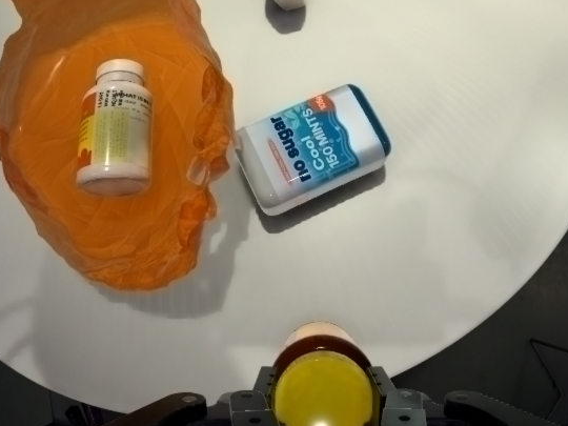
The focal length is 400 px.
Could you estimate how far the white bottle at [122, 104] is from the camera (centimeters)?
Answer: 23.7
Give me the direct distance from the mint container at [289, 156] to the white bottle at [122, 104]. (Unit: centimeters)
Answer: 12.3
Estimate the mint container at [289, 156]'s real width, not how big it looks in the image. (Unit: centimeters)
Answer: 6.2
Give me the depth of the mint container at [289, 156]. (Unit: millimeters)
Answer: 243
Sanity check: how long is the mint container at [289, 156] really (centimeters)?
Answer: 9.4
